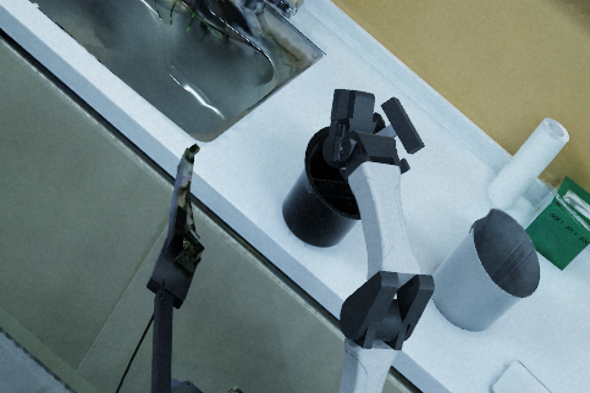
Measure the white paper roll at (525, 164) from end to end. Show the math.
Real size ~ 22.3 cm
Edges: (492, 204), (560, 124)
Apparent size = sqrt((560 - 492)**2 + (204 - 124)**2) = 105 px
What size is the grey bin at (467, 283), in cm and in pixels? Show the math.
Real size ~ 21.7 cm
Edges: (438, 310), (529, 236)
Apparent size = sqrt((529 - 438)**2 + (310 - 236)**2) = 117 px
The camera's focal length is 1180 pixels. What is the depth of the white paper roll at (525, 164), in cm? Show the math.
Depth = focal length * real size / apparent size = 1180 * 22.3 / 105 = 250.6 cm
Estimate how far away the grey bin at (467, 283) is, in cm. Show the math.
Depth = focal length * real size / apparent size = 1180 * 21.7 / 117 = 218.9 cm
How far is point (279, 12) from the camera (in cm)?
247.5
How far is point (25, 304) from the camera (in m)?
2.507
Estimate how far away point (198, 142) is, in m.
2.124
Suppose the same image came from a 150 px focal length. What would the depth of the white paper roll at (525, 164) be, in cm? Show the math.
Depth = focal length * real size / apparent size = 150 * 22.3 / 105 = 31.9 cm
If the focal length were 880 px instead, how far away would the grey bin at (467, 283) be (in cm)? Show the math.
Depth = focal length * real size / apparent size = 880 * 21.7 / 117 = 163.2 cm
